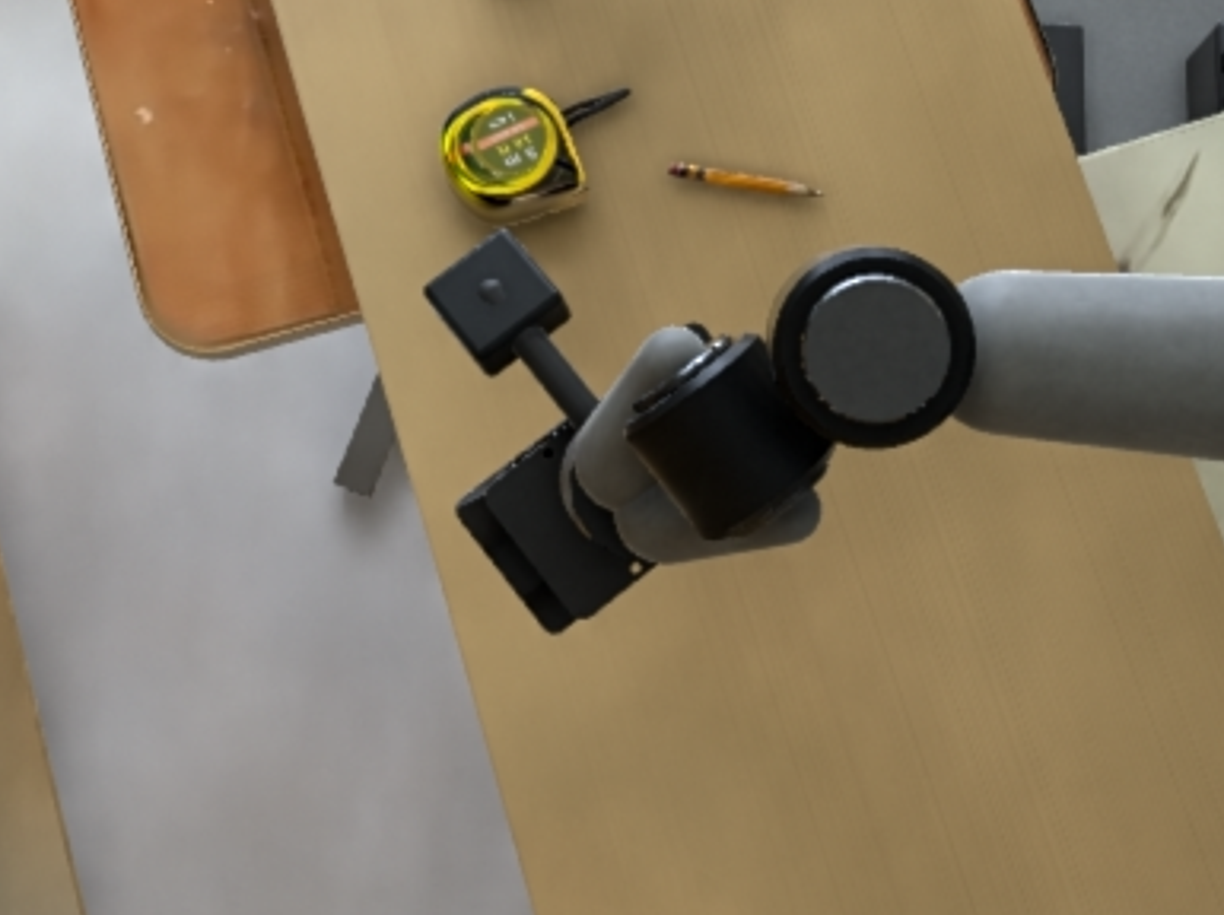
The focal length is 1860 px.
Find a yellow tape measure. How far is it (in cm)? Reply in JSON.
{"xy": [532, 176], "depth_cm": 93.4}
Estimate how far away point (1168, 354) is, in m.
0.58
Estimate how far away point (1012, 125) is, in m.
1.00
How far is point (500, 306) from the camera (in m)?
0.71
